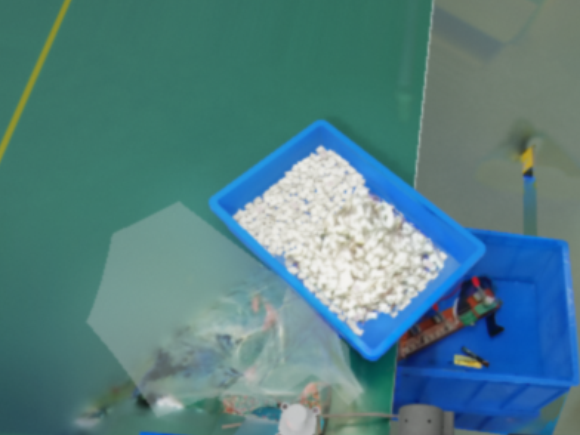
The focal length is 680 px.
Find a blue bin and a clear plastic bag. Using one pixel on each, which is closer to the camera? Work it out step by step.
Blue bin: pixel (449, 238), depth ≈ 127.7 cm
Clear plastic bag: pixel (185, 321), depth ≈ 110.7 cm
Comparison: 110.7 < 127.7
Closer: clear plastic bag
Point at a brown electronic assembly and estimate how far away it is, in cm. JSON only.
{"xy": [477, 301], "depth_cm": 180.1}
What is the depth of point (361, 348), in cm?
111.4
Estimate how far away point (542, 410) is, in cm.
160.7
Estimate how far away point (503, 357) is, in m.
1.773
